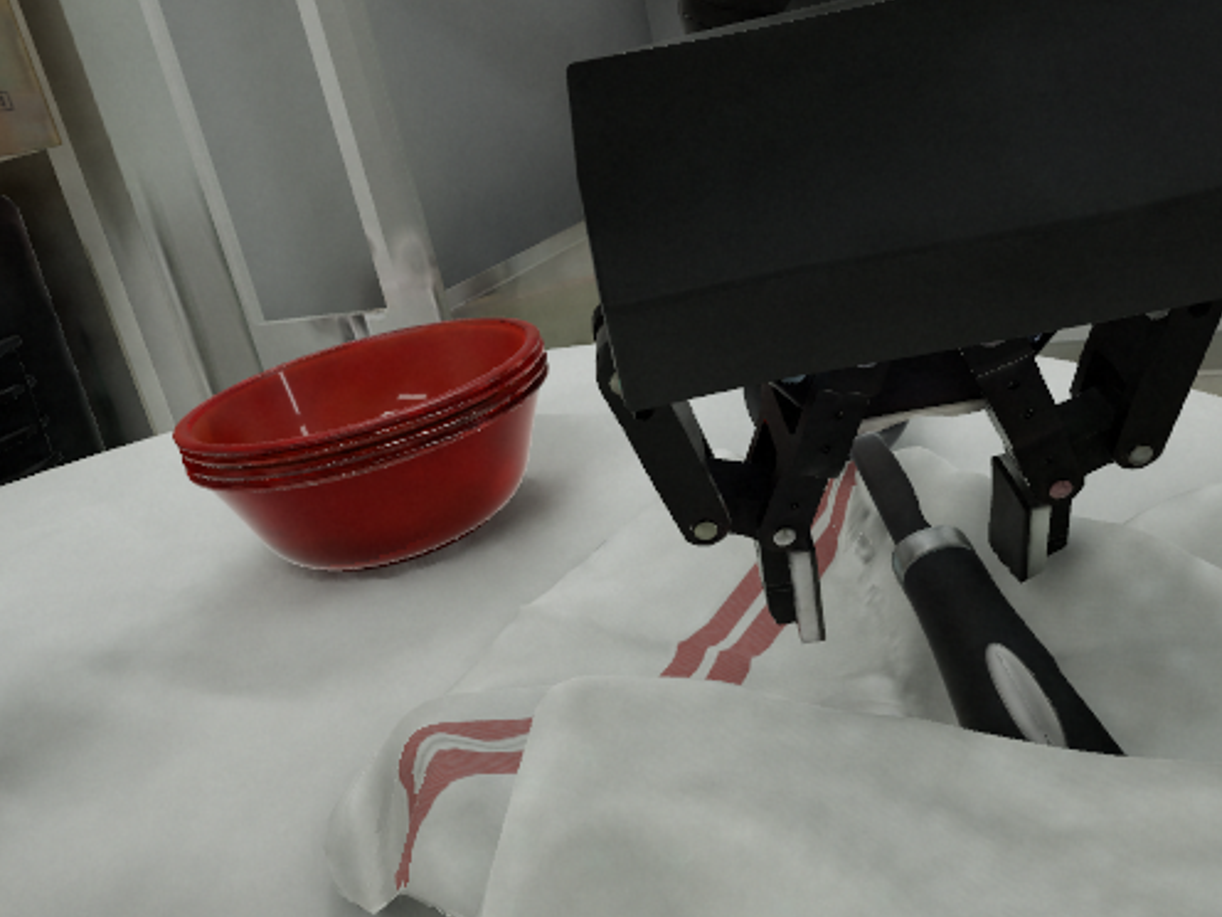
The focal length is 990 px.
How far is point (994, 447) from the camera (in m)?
0.402
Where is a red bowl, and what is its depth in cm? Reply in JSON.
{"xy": [351, 407], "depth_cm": 50.5}
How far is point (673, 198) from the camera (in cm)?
9.8
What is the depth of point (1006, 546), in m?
0.256
